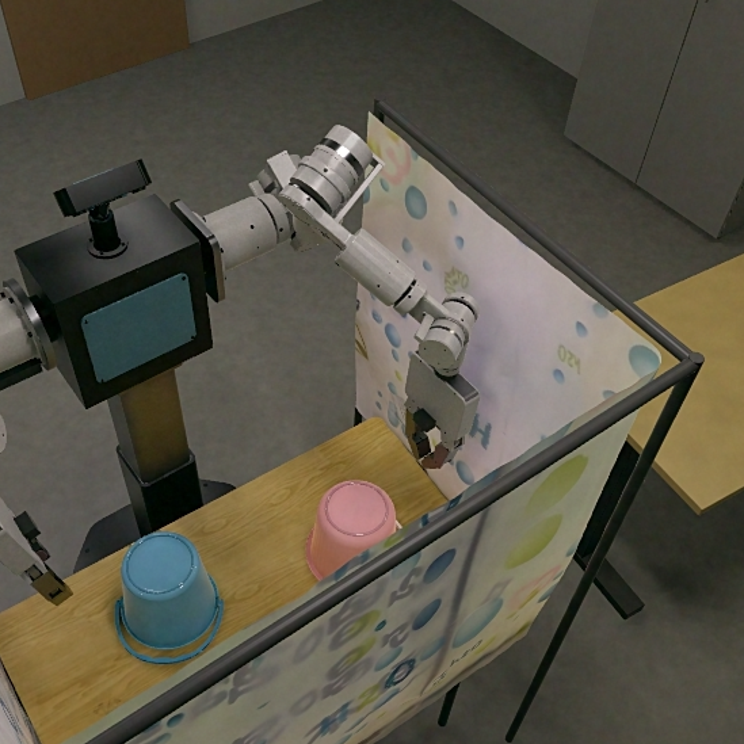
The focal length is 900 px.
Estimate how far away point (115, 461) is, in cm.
301.5
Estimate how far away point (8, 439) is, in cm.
306.3
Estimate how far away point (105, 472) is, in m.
2.986
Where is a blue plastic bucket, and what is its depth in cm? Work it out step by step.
Location: (184, 598)
Edges: (169, 532), (169, 663)
Apparent size = 663 - 532 = 131 px
Physical size: about 26.3 cm
Distance from the camera = focal length * physical size / apparent size = 900 * 26.3 / 131 = 180.7 cm
